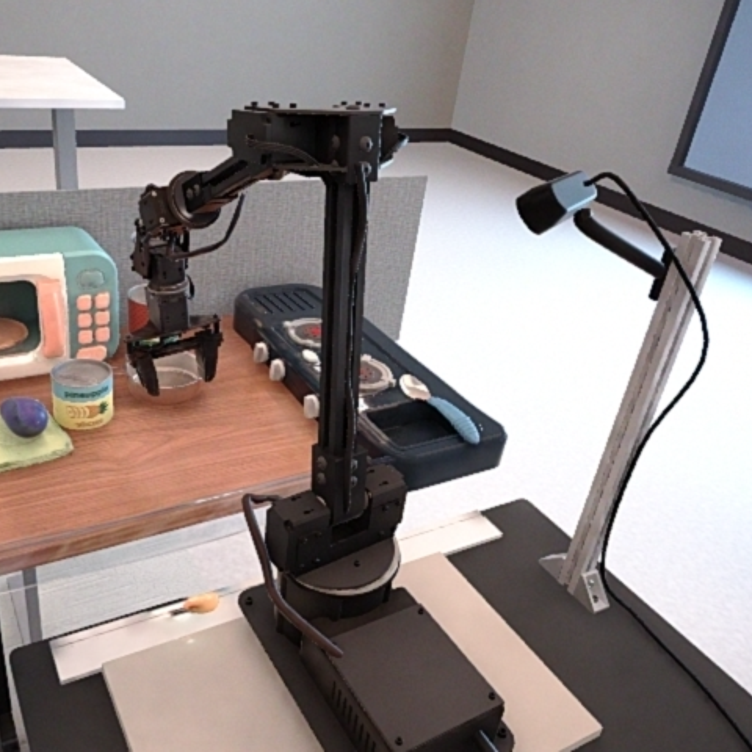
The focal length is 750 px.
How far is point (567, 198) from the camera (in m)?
0.489
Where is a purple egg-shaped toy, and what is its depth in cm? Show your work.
Location: (32, 425)
Opposite edges: (1, 417), (48, 417)
Apparent span = 48 − 1 = 47 px
Real span ≈ 4.8 cm
Depth = focal length × real span ÷ apparent span = 750 × 4.8 ÷ 47 = 76.6 cm
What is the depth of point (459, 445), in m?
0.802
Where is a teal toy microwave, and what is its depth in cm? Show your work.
Location: (61, 284)
Opposite edges: (5, 230), (15, 378)
Apparent span = √((15 − 5)² + (378 − 230)²) = 148 px
Real span ≈ 17.8 cm
Depth = focal length × real span ÷ apparent span = 750 × 17.8 ÷ 148 = 90.2 cm
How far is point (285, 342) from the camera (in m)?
0.975
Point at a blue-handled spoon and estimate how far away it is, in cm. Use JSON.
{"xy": [408, 387], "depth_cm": 88.8}
